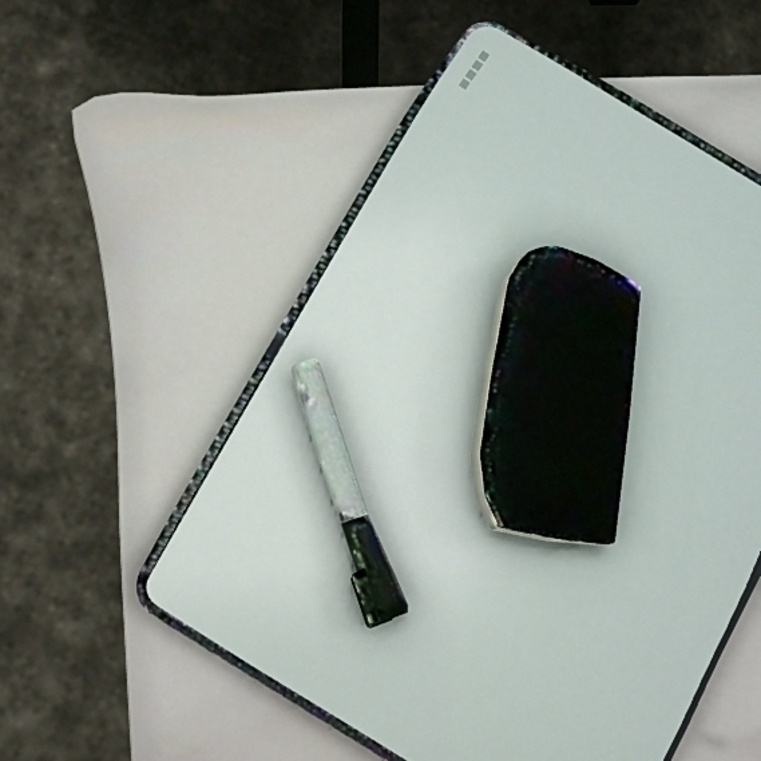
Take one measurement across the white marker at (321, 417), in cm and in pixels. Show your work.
True span ≈ 6.7 cm
Opposite edges: (303, 361), (354, 518)
Span in pixels = √((354 - 303)² + (518 - 361)²) = 165 px
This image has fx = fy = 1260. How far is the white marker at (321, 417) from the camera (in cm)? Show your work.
Distance from the camera = focal length · true span / span in pixels = 1260 · 6.7 / 165 = 51.2 cm
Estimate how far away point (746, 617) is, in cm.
52.9
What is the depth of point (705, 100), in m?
0.555
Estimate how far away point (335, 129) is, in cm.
54.3
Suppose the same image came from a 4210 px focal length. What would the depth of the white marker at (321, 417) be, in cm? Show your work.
Distance from the camera = focal length · true span / span in pixels = 4210 · 6.7 / 165 = 171.0 cm
